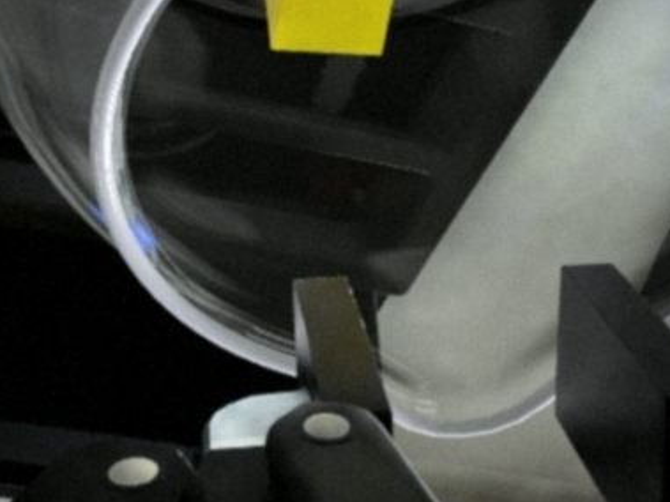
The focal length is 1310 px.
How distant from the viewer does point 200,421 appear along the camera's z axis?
37.2cm

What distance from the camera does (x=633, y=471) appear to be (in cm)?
14.8

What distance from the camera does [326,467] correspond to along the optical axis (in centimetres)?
11.9

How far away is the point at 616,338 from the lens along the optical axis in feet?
0.494

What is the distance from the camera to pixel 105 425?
0.359 meters

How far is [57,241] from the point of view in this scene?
15.19 inches

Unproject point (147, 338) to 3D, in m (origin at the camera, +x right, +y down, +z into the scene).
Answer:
(-0.055, 0.025, 0.380)

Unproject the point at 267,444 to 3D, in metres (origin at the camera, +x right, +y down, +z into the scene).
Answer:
(-0.006, 0.018, 0.125)

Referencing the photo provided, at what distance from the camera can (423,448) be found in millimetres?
521

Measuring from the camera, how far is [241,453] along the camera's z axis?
0.132m

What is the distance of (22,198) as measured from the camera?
35.4 centimetres
